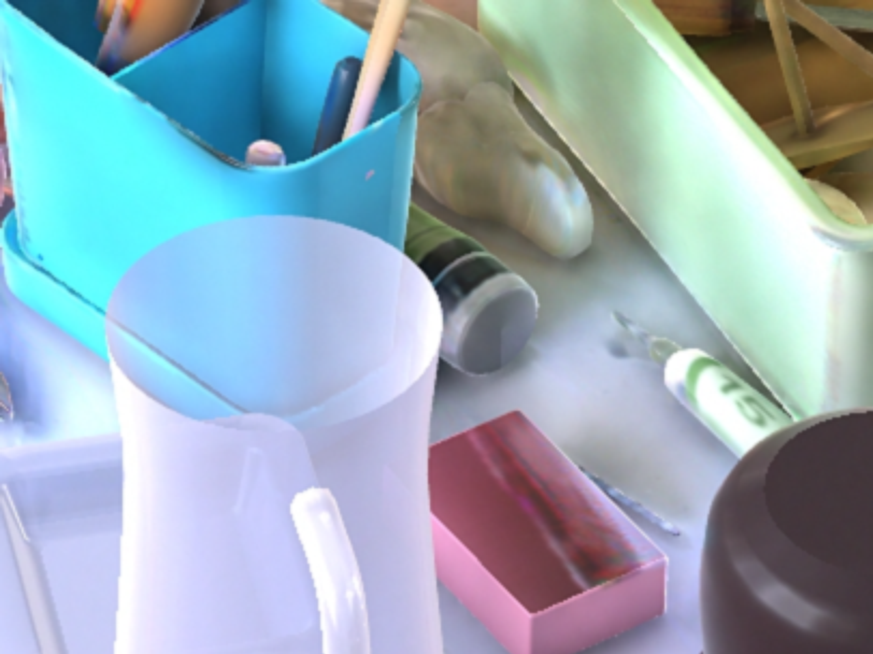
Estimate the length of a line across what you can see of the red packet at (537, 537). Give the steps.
Actual size ≈ 6.1 cm
Edges: (467, 608), (593, 483)
Size in the image = √((593 − 467)² + (608 − 483)²) = 177 px
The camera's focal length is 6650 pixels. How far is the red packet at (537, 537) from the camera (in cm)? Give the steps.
Depth = focal length × actual size / size in the image = 6650 × 6.1 / 177 = 229.2 cm
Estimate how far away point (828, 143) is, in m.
2.361
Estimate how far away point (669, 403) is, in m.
2.303
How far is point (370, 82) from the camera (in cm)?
222.7
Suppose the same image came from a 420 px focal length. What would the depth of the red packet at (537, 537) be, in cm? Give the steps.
Depth = focal length × actual size / size in the image = 420 × 6.1 / 177 = 14.5 cm
